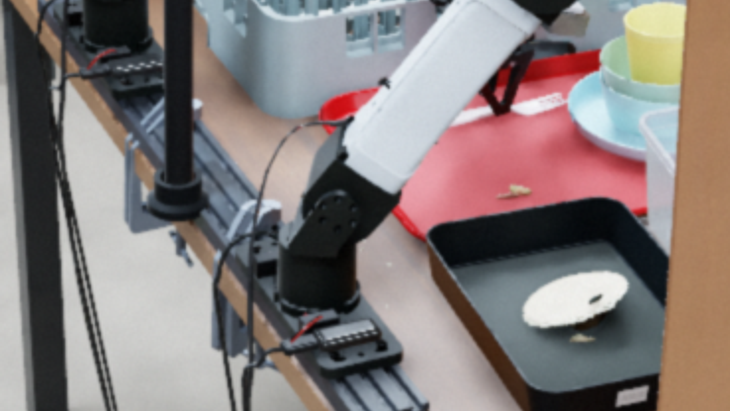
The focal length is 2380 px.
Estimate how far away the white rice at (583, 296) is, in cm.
199.8
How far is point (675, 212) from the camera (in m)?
1.317
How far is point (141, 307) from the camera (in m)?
3.341
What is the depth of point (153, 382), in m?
3.181
